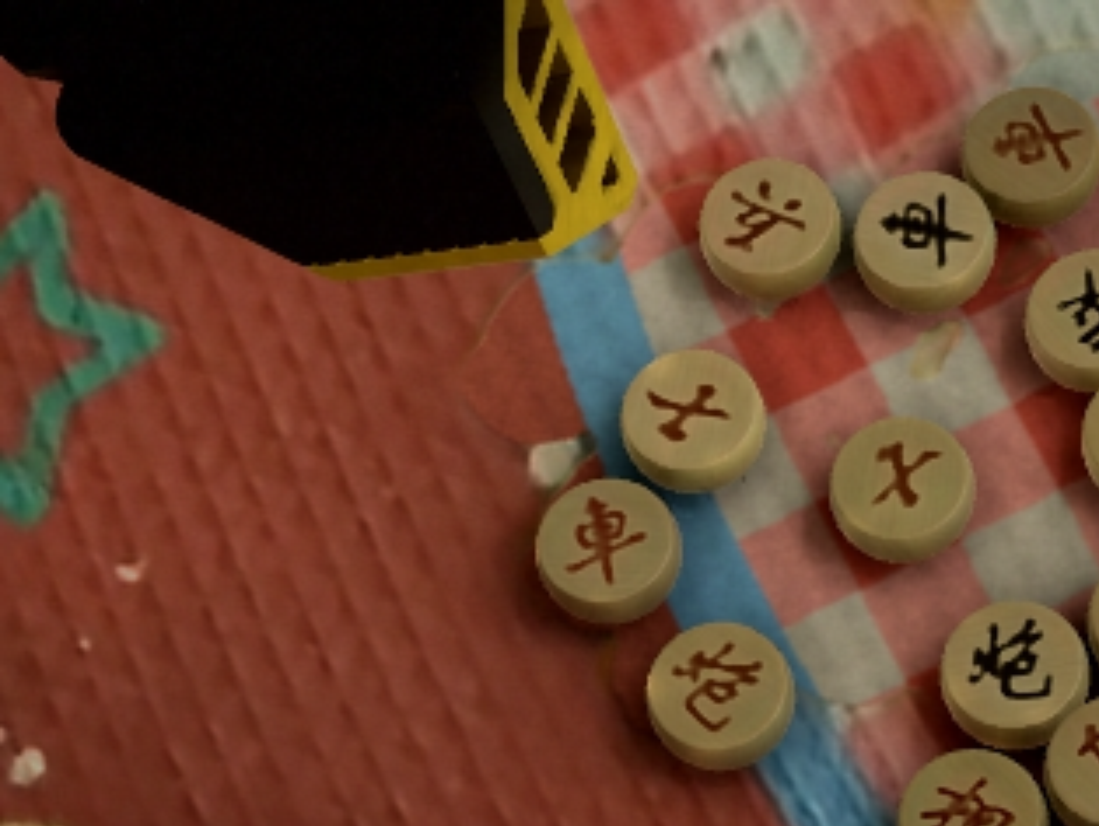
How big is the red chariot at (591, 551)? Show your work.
Actual size ≈ 2.7 cm
Opposite edges: (536, 551), (682, 551)
Apparent size = 682 − 536 = 146 px
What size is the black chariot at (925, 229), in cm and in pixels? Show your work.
Actual size ≈ 2.7 cm
Opposite edges: (925, 172), (925, 314)
Apparent size = 314 − 172 = 142 px
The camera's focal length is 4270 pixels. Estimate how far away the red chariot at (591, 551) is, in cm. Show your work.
Distance from the camera = focal length × actual size ÷ apparent size = 4270 × 2.7 ÷ 146 = 79.0 cm
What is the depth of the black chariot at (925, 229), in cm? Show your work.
Distance from the camera = focal length × actual size ÷ apparent size = 4270 × 2.7 ÷ 142 = 81.2 cm
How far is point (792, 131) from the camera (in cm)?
81.5
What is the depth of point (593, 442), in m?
0.79
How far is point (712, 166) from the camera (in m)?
0.81
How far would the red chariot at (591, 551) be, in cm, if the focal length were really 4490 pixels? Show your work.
Distance from the camera = focal length × actual size ÷ apparent size = 4490 × 2.7 ÷ 146 = 83.0 cm
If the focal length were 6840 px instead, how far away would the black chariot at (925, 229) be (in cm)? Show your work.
Distance from the camera = focal length × actual size ÷ apparent size = 6840 × 2.7 ÷ 142 = 130.1 cm
